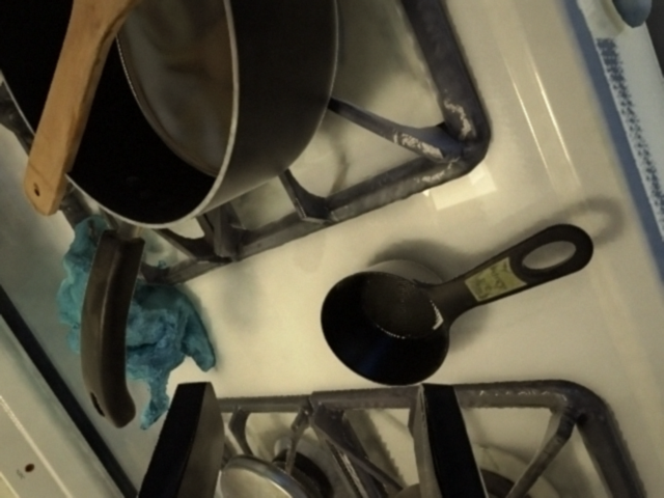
Okay, point (1, 350) versus point (616, 174): which one's closer to the camera?
Point (616, 174)
How far are the burner grate at (463, 145) and point (547, 387) from each other? Roughly is fine.
Approx. 15 centimeters
camera to point (19, 35) distance pls
Roughly is fine.
Approx. 25 centimeters
I'm trying to figure out how much farther back point (408, 245) is than the burner grate at (463, 145). Any idea? Roughly is fine.
Approx. 5 centimeters
Distance from camera to point (445, 223): does it exceed 60 centimeters? Return a boolean.
False
